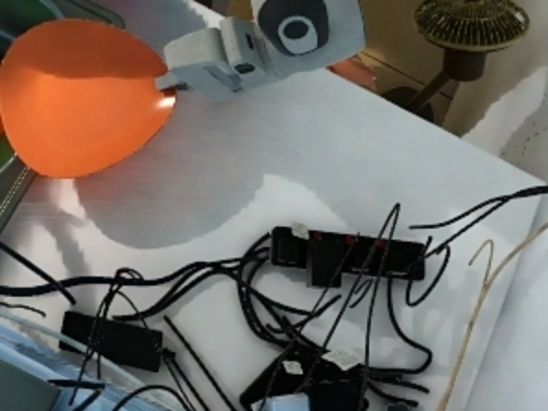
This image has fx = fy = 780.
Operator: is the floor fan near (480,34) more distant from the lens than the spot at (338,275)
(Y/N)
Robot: Y.
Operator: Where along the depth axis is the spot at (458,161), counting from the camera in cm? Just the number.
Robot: 125
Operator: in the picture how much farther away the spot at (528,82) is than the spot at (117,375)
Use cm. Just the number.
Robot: 53
